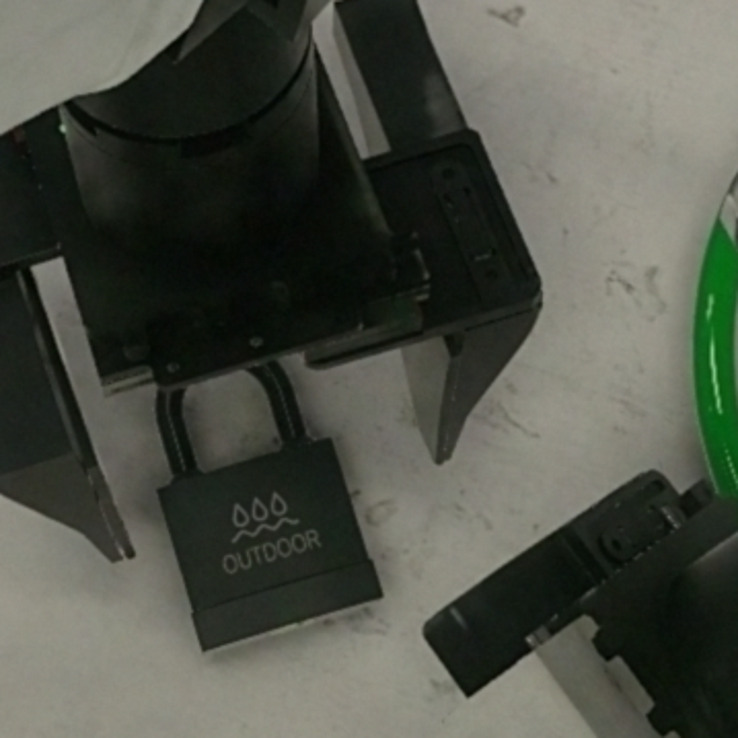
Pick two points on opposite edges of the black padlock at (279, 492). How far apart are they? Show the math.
Physical size ≈ 5.4 cm
Edge pixels: (166, 526), (342, 474)
Size in pixels = √((342 - 166)² + (526 - 474)²) = 184 px
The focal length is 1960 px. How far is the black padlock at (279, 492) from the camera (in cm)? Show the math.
Depth = focal length · physical size / size in pixels = 1960 · 5.4 / 184 = 57.5 cm
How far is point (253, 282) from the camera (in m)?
0.456
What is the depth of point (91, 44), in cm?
29.0
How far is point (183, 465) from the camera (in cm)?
58.2
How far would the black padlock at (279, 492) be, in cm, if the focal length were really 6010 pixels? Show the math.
Depth = focal length · physical size / size in pixels = 6010 · 5.4 / 184 = 176.4 cm
